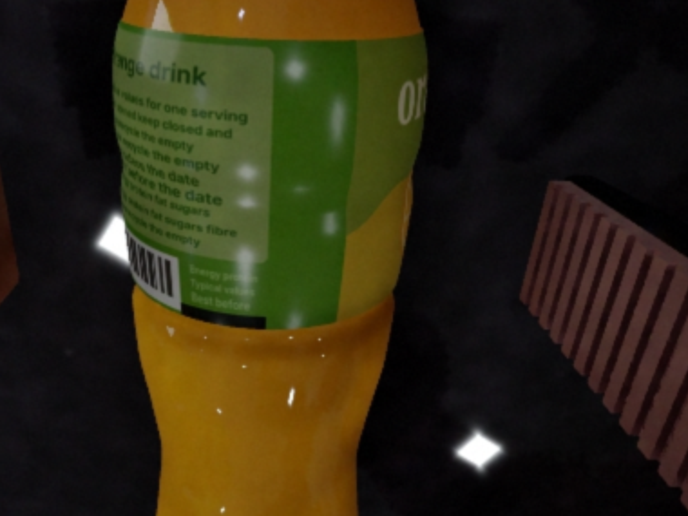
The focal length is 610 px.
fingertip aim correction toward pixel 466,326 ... 0.05 m to the right, then 0.04 m down
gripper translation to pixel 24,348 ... 0.06 m to the left, then 0.04 m down, then 0.02 m forward
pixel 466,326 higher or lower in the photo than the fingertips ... lower
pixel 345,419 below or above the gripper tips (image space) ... below
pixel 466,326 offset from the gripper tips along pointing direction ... 0.02 m
